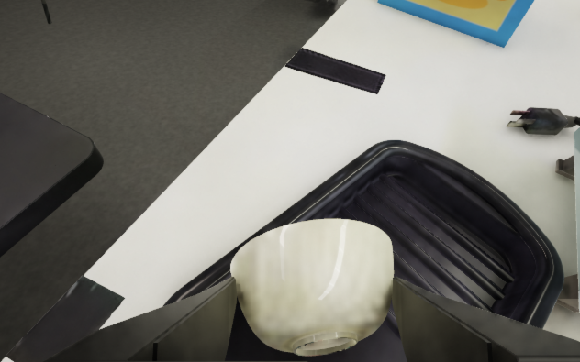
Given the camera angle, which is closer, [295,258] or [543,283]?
[295,258]

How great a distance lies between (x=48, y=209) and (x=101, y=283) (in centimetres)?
7.5

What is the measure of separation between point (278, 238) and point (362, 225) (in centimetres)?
3.6

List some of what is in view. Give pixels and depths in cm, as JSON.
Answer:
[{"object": "cream bowl", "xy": [286, 293], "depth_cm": 12.0}]

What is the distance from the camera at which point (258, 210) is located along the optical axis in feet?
0.80

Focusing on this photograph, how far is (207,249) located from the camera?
8.77 inches

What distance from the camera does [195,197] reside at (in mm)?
247

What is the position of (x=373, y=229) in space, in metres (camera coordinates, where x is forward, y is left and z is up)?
(0.134, -0.036, -0.021)

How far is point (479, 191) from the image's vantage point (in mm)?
232

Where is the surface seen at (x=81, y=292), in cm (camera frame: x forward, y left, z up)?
(20.2, 12.8, -6.9)

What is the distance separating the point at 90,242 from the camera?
41.19 inches

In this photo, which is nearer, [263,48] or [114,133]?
[114,133]

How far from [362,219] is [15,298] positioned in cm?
112.9

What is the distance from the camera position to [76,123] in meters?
1.35

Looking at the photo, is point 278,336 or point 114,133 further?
point 114,133

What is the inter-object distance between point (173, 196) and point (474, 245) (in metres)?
0.23

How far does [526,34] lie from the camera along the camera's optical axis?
1.456 ft

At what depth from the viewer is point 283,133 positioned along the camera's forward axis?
0.29 meters
